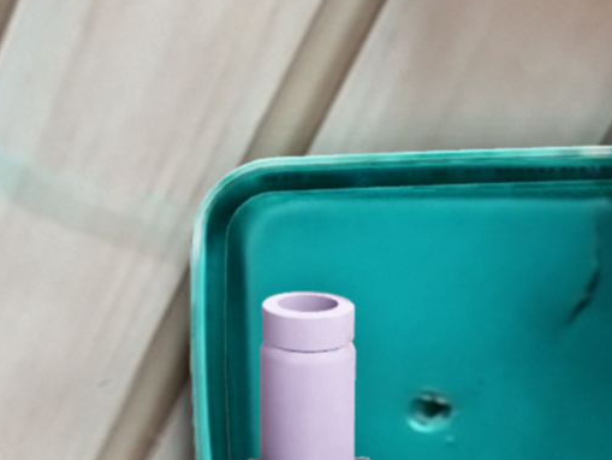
So how far away from us is pixel (523, 48) in this picture?
1: 12.4 centimeters
2: 23.0 centimeters
3: 42.4 centimeters
Answer:
1
Kindly provide the distance between pixel (515, 95) and pixel (343, 84).
1: 3.1 centimeters
2: 1.4 centimeters
Answer:
1
How far from the camera would you say pixel (515, 95) is?
1: 6.3 centimeters
2: 3.2 centimeters
3: 25.2 centimeters
4: 12.6 centimeters
Answer:
4
